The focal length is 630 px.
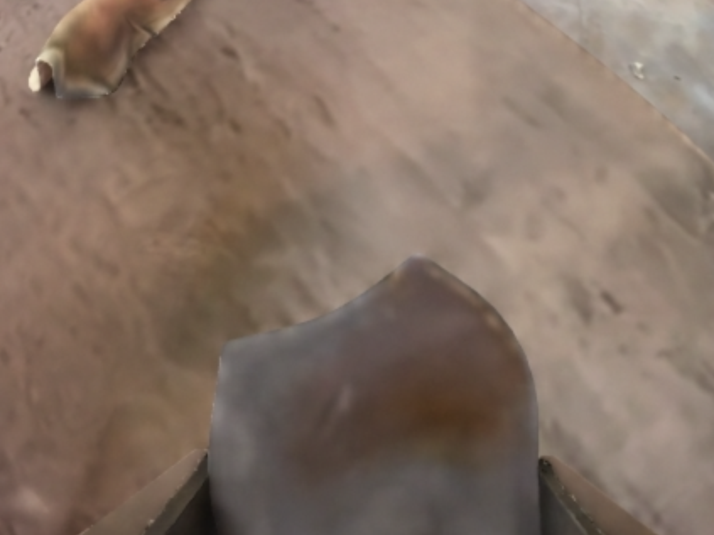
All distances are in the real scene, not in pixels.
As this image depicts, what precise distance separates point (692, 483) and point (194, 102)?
176 millimetres

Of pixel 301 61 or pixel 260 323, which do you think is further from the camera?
pixel 301 61

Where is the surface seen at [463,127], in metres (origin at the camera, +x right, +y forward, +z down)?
(0.031, 0.179, -0.041)

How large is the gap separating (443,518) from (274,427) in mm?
27

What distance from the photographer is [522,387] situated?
0.306 feet

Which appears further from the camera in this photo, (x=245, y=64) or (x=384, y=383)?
(x=245, y=64)

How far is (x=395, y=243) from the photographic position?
162 millimetres

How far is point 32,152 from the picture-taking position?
17.3cm

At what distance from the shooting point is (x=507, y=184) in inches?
6.73

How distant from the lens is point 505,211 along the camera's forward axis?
16.7 centimetres

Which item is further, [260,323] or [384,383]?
[260,323]

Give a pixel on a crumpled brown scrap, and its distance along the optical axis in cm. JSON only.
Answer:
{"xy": [100, 29], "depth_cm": 18.3}

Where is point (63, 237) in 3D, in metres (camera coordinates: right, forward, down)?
(-0.081, 0.160, -0.009)

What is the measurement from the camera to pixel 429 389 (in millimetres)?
92

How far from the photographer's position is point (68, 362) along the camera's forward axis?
0.475 ft

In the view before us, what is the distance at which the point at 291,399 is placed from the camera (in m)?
0.090

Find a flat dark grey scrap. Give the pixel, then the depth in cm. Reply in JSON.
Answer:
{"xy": [438, 480], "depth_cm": 8.3}

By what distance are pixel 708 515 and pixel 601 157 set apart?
0.350 feet

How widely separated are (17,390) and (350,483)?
0.340 feet
